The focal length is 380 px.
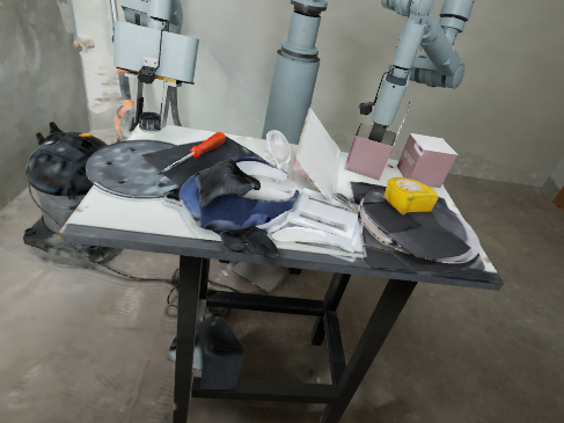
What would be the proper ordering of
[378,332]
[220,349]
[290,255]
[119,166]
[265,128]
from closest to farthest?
[290,255], [119,166], [378,332], [220,349], [265,128]

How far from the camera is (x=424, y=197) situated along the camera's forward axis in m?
0.743

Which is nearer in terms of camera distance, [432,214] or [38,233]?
[432,214]

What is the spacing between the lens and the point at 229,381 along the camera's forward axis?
1016 mm

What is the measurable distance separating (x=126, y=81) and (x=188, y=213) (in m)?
1.624

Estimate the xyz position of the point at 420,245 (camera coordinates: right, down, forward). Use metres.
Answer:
(0.248, 0.060, 0.669)

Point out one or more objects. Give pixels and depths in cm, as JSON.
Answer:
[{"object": "yellow tape measure", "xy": [425, 201], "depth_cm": 75.0}, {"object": "black hose end cuff", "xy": [153, 123], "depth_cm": 77.8}, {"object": "blue headgear", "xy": [262, 211], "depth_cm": 65.7}, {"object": "white board", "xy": [310, 160], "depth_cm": 75.7}, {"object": "grey sanding disc", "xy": [137, 180], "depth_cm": 71.1}]

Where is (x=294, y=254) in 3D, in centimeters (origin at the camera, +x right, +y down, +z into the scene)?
(2.1, 7.2, 63.1)

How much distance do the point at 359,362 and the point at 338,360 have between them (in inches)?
8.02

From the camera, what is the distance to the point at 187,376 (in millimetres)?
946

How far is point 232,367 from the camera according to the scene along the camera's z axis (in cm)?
104.8

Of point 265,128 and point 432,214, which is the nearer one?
point 432,214

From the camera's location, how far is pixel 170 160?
2.566ft

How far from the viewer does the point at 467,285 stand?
2.182 ft

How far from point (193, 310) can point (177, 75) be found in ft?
1.557

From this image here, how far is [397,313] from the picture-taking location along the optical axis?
32.23 inches

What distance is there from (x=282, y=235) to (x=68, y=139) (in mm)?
1094

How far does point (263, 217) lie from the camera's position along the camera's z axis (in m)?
0.653
